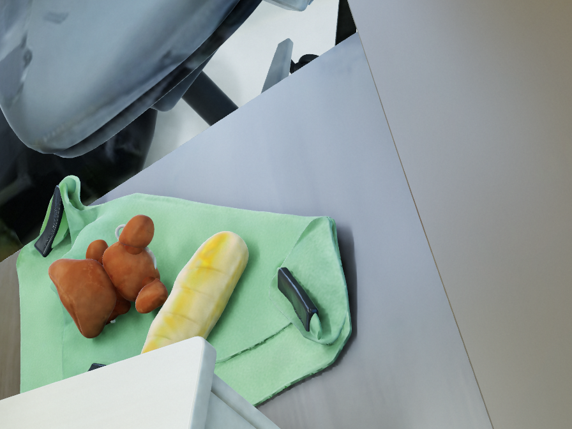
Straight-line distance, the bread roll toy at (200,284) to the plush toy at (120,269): 2.7 inches.
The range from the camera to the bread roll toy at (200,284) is 25.8 inches.
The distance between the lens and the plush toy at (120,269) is 27.5 inches.
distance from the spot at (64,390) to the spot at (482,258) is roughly 8.7 inches
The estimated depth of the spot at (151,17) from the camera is 54.9 inches.
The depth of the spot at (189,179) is 30.7 inches.
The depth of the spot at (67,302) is 27.4 inches.
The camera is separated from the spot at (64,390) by 20.6 inches.
